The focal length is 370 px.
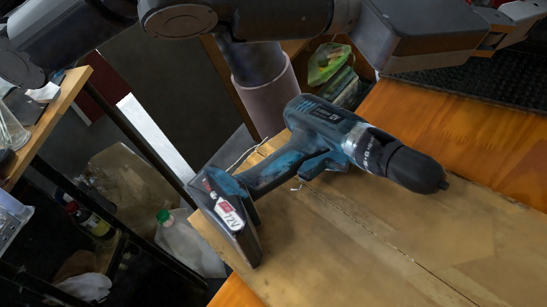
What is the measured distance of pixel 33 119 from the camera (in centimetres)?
90.6

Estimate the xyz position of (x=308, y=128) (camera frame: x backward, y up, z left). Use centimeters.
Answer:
(-45.1, 3.1, -4.3)

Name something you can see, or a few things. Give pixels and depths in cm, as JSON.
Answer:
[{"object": "blue cordless drill", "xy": [230, 204], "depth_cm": 38.8}, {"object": "white cloth", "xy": [90, 289], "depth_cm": 99.5}]

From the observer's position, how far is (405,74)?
21.75 inches

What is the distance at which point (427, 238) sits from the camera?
37.5 centimetres

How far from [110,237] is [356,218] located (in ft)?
2.956

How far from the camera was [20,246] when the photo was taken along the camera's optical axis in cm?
91.5

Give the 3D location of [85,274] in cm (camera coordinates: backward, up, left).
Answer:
(-98.7, -32.4, 50.2)

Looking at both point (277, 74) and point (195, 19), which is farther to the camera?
point (277, 74)

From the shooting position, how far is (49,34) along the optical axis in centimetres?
32.1

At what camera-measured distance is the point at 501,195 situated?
1.241 ft

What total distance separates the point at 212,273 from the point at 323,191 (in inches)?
46.06

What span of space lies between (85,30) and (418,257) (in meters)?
0.372

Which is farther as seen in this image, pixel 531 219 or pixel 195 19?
pixel 531 219

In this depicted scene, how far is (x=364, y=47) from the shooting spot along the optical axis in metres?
0.325

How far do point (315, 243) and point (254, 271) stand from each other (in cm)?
7.5

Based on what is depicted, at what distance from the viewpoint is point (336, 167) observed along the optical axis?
1.396 feet

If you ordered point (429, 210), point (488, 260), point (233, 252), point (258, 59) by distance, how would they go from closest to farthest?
point (488, 260)
point (429, 210)
point (233, 252)
point (258, 59)
